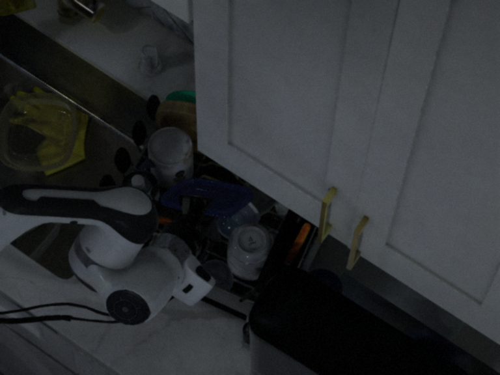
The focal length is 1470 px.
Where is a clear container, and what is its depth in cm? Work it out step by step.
Location: (51, 125)
Edges: (39, 92), (39, 171)
Size in pixels = 171 − 92 = 79 px
True size ≈ 17.3 cm
Distance = focal length × true size / size in pixels = 1470 × 17.3 / 79 = 321.9 cm
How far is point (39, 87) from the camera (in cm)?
314.9
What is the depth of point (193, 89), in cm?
288.6
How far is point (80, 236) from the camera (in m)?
2.33
